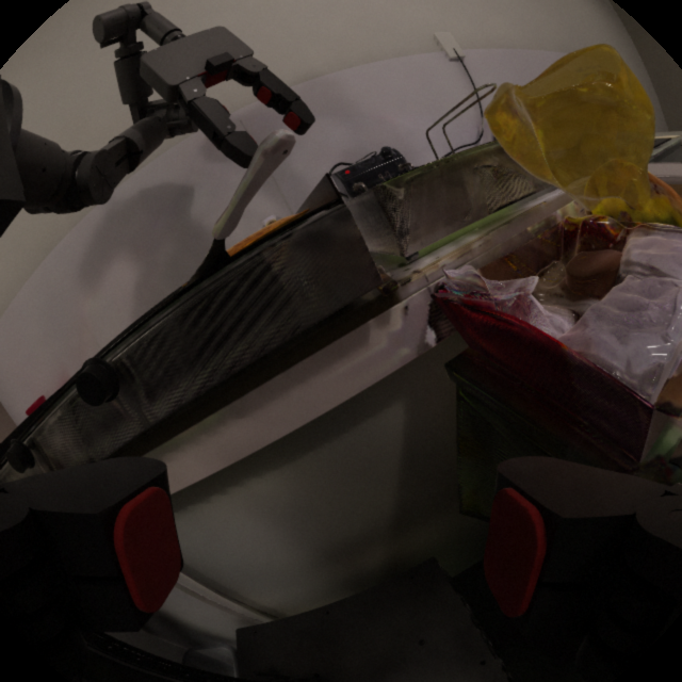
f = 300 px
spatial distance the griddle at column 194, row 336 to the brown food chunk at column 596, row 271: 17.1 in.
the point at column 449, row 285–the white handled spatula at column 270, row 155 distance: 8.3 in.
camera range to the point at column 305, row 662: 13.7 in.
larger camera distance the griddle at column 194, row 336 or the white handled spatula at column 270, row 155: The griddle.
relative depth the point at column 376, row 677 wrt the point at column 182, row 326: 1.5 in.
